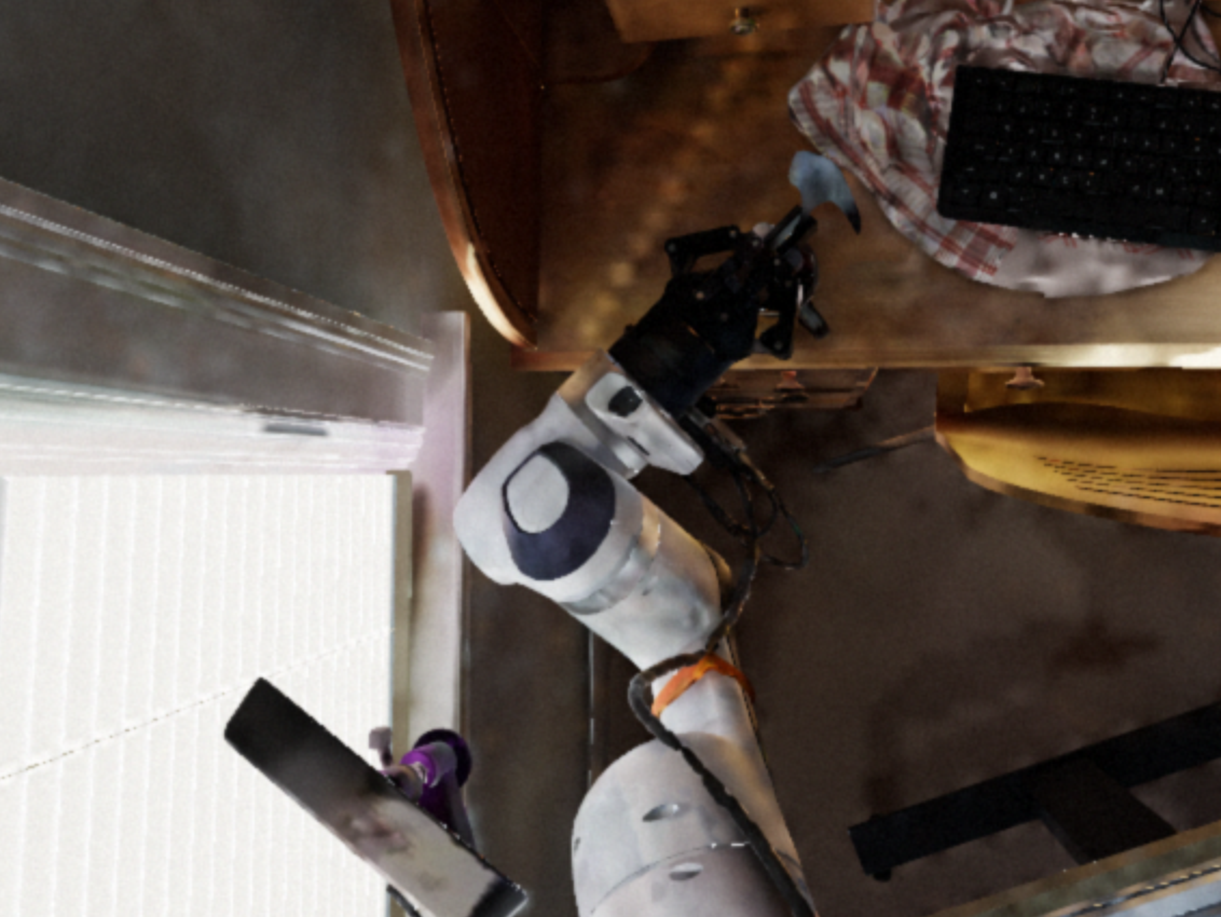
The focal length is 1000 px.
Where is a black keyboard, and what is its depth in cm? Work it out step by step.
Pixel: (1135, 188)
Endpoints: (1178, 247), (1198, 88)
Size in pixels = sqrt((1198 - 1178)**2 + (247 - 88)**2) = 160 px
Actual size ~ 13.4 cm
Distance = focal length * actual size / size in pixels = 1000 * 13.4 / 160 = 83.8 cm
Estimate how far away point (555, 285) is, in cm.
97.3
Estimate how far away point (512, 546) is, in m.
0.67
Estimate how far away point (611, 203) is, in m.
0.97
